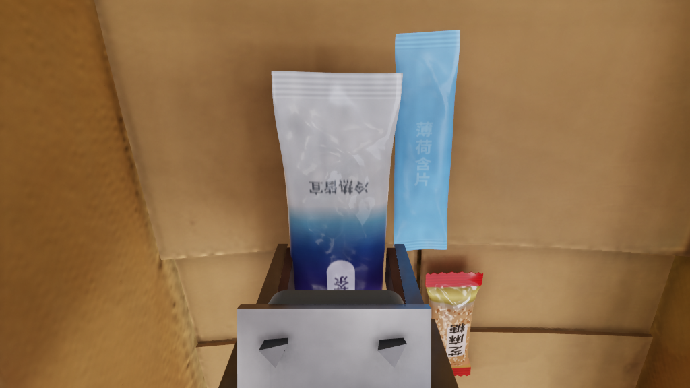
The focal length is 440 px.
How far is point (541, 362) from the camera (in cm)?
24.4
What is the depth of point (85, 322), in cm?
15.5
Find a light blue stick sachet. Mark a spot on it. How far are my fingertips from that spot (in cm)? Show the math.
Where the fingertips would meet: pixel (341, 263), depth: about 16.8 cm
Light blue stick sachet: pixel (427, 154), depth: about 18.5 cm
Forward = object depth - fingertip depth = 18.5 - 16.8 = 1.7 cm
Right of the fingertips: about 3.6 cm
Down from the fingertips: about -4.3 cm
Distance = sqrt(forward^2 + right^2 + down^2) = sqrt(1.7^2 + 3.6^2 + (-4.3)^2) = 5.9 cm
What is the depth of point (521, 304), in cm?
23.2
